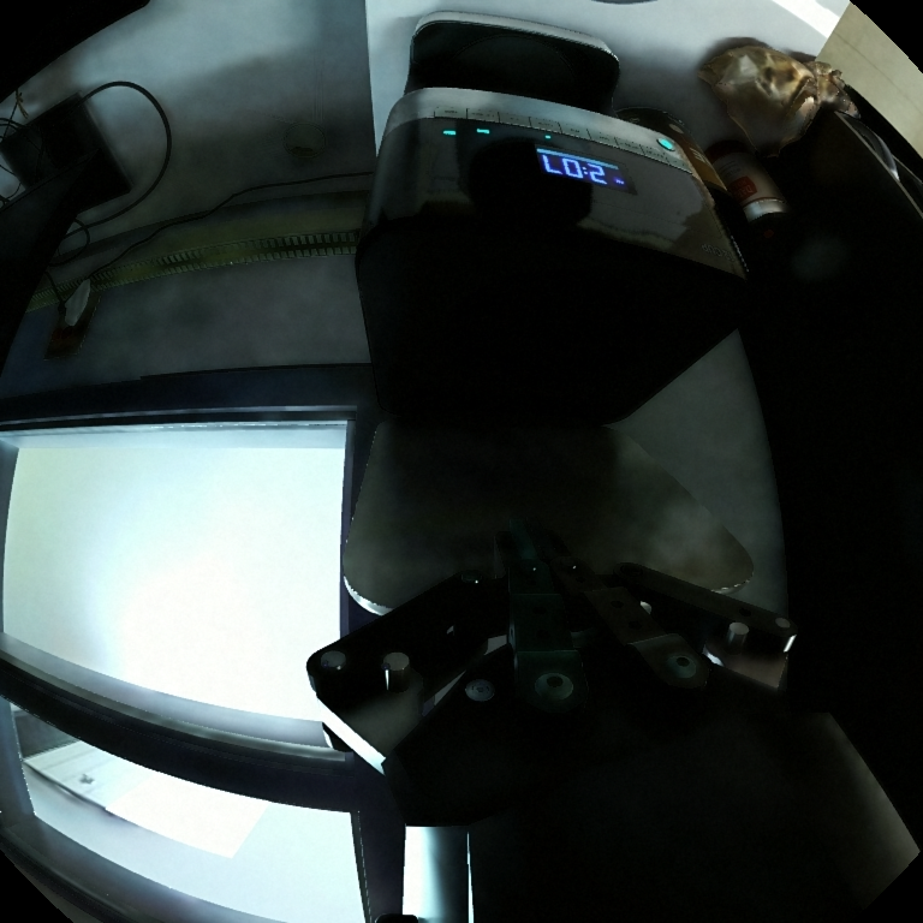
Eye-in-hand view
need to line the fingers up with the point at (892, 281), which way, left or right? Going by the photo, right.
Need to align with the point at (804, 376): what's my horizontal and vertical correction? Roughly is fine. Slide 15 inches to the right and 3 inches up.
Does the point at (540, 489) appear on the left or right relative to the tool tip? Looks like right.
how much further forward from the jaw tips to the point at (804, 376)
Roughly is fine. Something like 8 inches.
